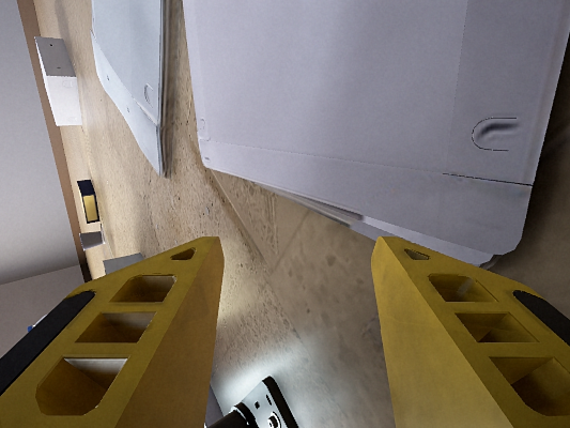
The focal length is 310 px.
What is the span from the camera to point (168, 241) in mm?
509

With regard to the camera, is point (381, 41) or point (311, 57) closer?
point (381, 41)

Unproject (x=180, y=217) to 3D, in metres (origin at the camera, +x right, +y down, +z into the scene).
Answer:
(-0.145, 0.005, 0.432)

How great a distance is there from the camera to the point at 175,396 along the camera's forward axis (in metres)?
0.063

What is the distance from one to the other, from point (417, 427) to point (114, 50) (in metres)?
0.516

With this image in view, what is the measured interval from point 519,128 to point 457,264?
0.157 ft

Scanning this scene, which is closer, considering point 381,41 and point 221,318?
point 381,41

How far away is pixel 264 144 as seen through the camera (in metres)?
0.197

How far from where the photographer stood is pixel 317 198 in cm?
17.2

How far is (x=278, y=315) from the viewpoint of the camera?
266 millimetres

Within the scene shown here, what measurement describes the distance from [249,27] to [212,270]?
15.8 centimetres

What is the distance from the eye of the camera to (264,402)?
29.9 centimetres

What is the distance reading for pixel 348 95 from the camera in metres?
0.136

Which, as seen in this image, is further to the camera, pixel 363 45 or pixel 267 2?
pixel 267 2

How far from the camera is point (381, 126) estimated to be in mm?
126

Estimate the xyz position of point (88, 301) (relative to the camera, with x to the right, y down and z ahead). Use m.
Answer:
(-0.041, 0.018, 0.065)

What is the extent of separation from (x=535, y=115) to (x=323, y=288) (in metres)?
0.151
